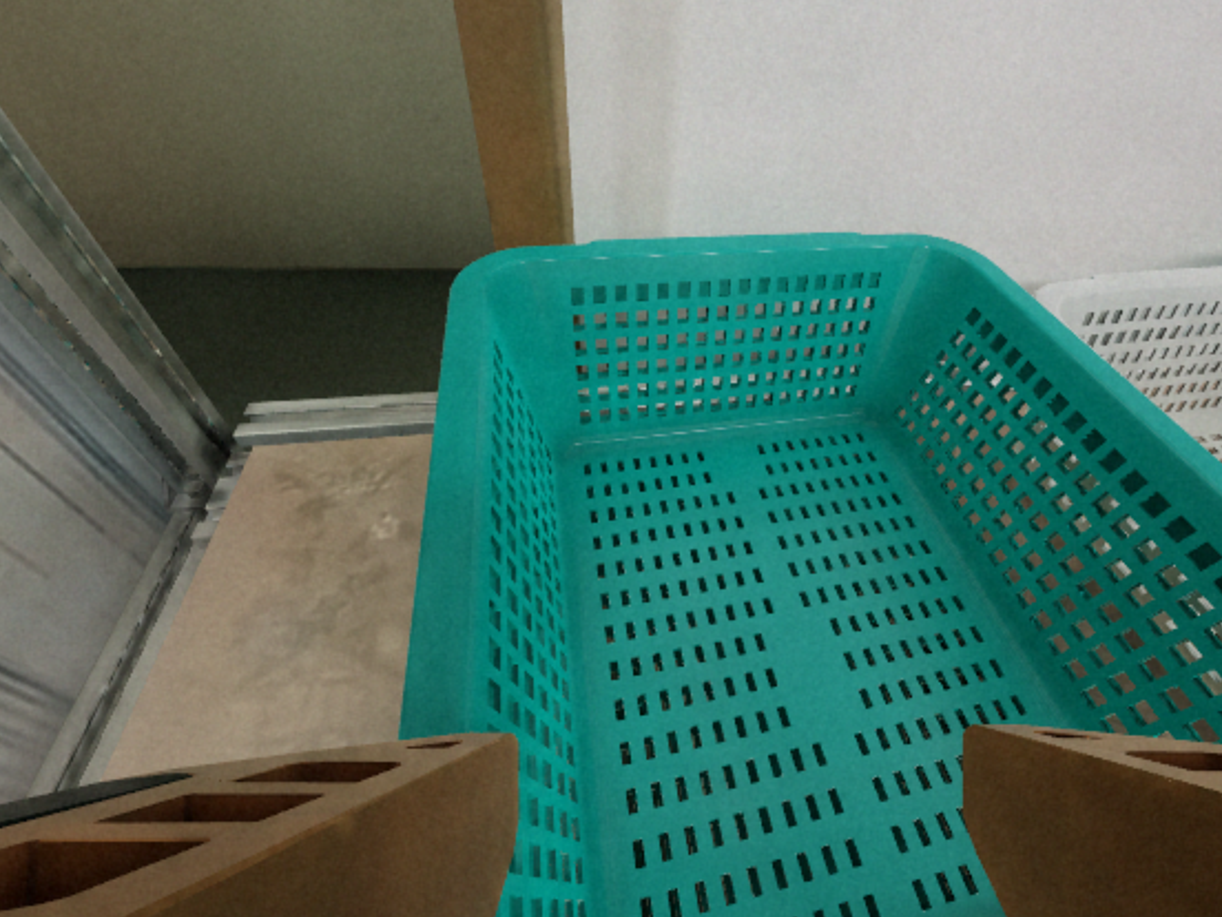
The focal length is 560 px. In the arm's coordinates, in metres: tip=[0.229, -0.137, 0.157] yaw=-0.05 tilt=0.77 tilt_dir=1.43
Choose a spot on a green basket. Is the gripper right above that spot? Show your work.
Green basket: pixel (494, 322)
Spot straight below the gripper: (665, 887)
Gap right in the picture ≈ -0.083 m
Gap up in the picture ≈ 0.180 m
Picture right, in the arm's axes = (cos(yaw), sin(yaw)) = (cos(-0.05), sin(-0.05)) = (0.999, -0.050)
Picture up, in the arm's axes = (-sin(yaw), cos(yaw)) = (0.050, 0.999)
Move = gap right × picture right + gap up × picture up = -0.083 × (0.999, -0.050) + 0.180 × (0.050, 0.999) = (-0.074, 0.184) m
New position = tip + move = (0.229, -0.137) + (-0.074, 0.184) = (0.155, 0.047) m
Distance to move = √((-0.074)² + 0.184²) = 0.198 m
Lined up (within 0.02 m)? 0.198 ≥ 0.02, so no
